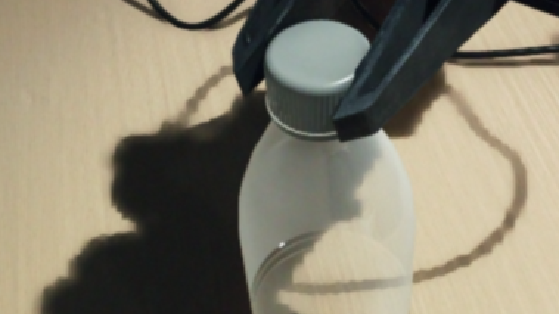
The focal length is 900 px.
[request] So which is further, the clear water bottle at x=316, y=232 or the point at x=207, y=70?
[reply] The point at x=207, y=70
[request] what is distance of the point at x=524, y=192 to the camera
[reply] 481 mm
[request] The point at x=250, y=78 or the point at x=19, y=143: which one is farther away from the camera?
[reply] The point at x=19, y=143
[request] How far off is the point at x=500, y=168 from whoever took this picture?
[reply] 493 mm
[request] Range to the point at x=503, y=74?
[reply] 545 mm
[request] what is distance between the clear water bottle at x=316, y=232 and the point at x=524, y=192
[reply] 249 mm
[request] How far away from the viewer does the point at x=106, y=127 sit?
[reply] 531 mm
